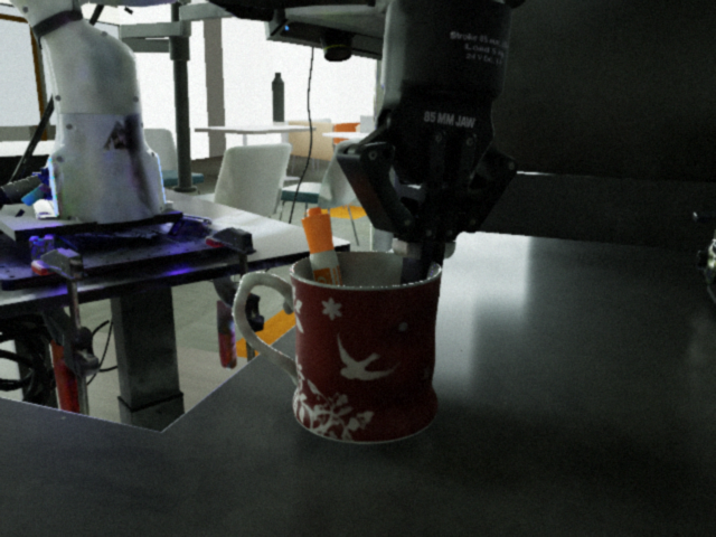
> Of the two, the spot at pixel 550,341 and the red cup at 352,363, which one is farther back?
the spot at pixel 550,341
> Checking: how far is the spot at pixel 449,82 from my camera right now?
about 32.3 centimeters
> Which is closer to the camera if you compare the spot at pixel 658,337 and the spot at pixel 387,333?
the spot at pixel 387,333
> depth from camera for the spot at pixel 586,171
about 93.4 centimeters
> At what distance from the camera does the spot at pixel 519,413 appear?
about 39.9 centimeters
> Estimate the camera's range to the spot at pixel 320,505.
about 30.4 centimeters
